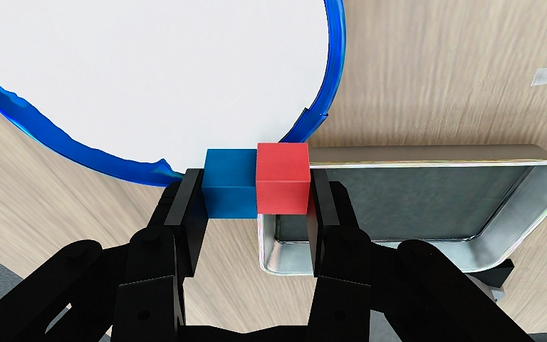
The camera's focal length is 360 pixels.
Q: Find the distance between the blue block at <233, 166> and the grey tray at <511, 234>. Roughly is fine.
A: Approx. 0.24 m
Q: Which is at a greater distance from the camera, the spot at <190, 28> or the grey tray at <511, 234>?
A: The grey tray at <511, 234>
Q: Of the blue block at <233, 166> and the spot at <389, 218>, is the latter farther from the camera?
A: Yes
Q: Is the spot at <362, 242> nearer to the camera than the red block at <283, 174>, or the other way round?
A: The spot at <362, 242>
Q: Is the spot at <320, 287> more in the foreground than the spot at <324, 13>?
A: Yes
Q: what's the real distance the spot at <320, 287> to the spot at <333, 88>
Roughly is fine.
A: Approx. 0.09 m
